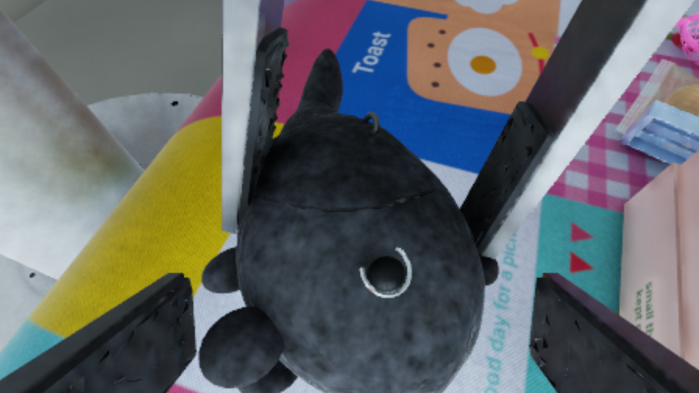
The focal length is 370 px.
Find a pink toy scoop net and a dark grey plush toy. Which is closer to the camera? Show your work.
Pink toy scoop net: pixel (693, 42), depth ≈ 31.5 cm
Dark grey plush toy: pixel (369, 240), depth ≈ 8.2 cm
Comparison: 8.2 < 31.5
Closer: dark grey plush toy
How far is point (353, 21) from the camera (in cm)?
37.0
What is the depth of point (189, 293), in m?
0.09
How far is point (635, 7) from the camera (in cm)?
7.0
